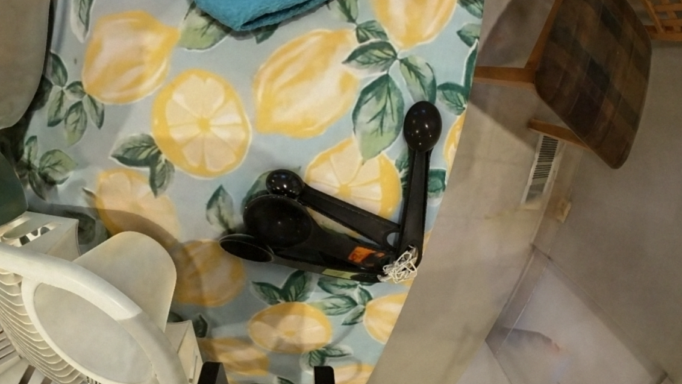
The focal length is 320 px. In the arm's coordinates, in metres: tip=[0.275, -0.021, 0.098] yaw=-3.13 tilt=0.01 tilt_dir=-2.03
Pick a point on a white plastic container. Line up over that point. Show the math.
White plastic container: pixel (126, 302)
Going straight down, the gripper lands at: (284, 214)
Offset right in the picture ≈ -0.077 m
Offset up in the picture ≈ -0.001 m
Picture right, in the arm's axes = (cos(yaw), sin(yaw)) = (cos(-3.13), sin(-3.13)) = (-1.000, -0.012)
Picture up, in the arm's axes = (-sin(yaw), cos(yaw)) = (0.012, -1.000)
Move = offset right × picture right + offset up × picture up = -0.077 × (-1.000, -0.012) + (-0.001) × (0.012, -1.000) = (0.077, 0.002) m
New position = tip + move = (0.275, -0.021) + (0.077, 0.002) = (0.352, -0.019) m
Length of the move = √(0.077² + 0.002²) = 0.077 m
Lined up before the move (within 0.02 m)? 0.077 ≥ 0.02, so no
